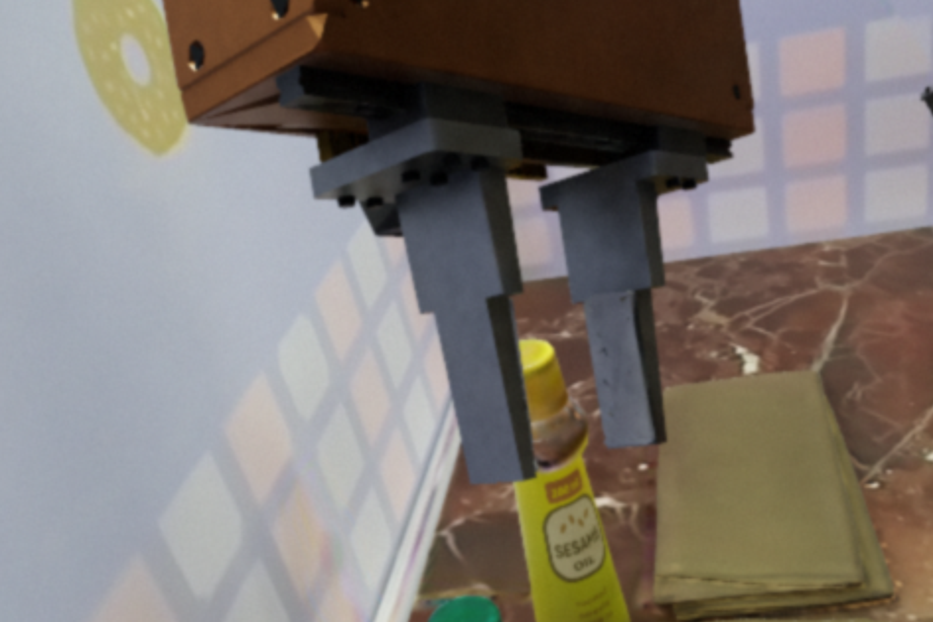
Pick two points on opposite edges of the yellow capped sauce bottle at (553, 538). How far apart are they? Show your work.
Actual size: about 4.2 cm
Opposite edges: (525, 545), (603, 528)
Apparent size = sqrt((603 - 525)^2 + (545 - 528)^2) = 80 px
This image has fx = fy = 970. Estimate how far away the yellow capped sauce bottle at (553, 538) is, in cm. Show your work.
Distance = focal length * actual size / apparent size = 970 * 4.2 / 80 = 50.9 cm
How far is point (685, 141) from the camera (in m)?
0.249
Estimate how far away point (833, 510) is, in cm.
59.4
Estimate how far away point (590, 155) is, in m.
0.251
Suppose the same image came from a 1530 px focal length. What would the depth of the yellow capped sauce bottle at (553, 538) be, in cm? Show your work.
Distance = focal length * actual size / apparent size = 1530 * 4.2 / 80 = 80.3 cm
